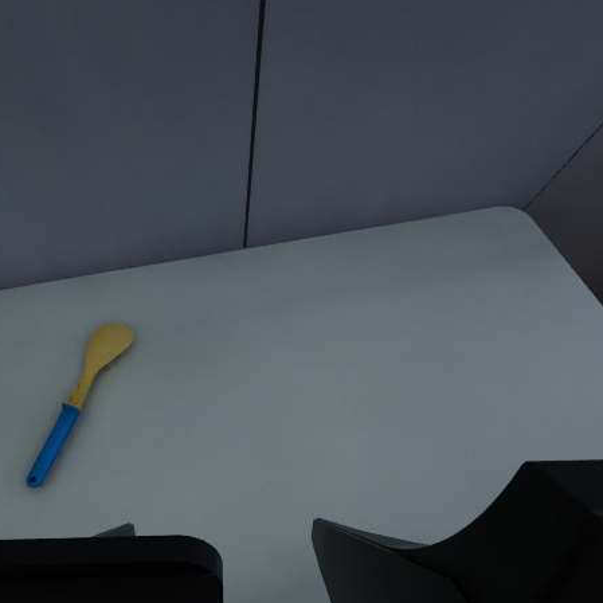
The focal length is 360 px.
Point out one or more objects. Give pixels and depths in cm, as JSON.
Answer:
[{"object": "yellow utensil", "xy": [100, 347], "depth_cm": 32.3}]

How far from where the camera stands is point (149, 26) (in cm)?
25.6

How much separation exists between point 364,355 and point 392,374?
0.034 metres

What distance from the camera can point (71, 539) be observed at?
0.096 feet

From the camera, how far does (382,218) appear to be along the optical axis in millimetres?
508

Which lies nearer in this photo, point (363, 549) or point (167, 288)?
point (363, 549)

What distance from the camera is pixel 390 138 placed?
413 millimetres

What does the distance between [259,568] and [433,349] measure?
0.281m

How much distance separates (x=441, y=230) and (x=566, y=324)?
0.174m

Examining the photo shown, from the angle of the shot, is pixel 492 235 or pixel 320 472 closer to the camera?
pixel 320 472

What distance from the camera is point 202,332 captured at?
374 millimetres

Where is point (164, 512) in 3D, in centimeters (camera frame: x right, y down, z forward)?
(-12.0, 18.4, 26.3)

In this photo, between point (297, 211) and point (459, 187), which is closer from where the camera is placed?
point (297, 211)

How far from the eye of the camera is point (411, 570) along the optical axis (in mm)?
76

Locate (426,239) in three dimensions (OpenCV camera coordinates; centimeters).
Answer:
(14.0, -6.4, 51.7)

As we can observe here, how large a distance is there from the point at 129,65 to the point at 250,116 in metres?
0.101

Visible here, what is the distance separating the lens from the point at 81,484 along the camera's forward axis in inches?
10.20

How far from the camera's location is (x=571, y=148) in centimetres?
53.9
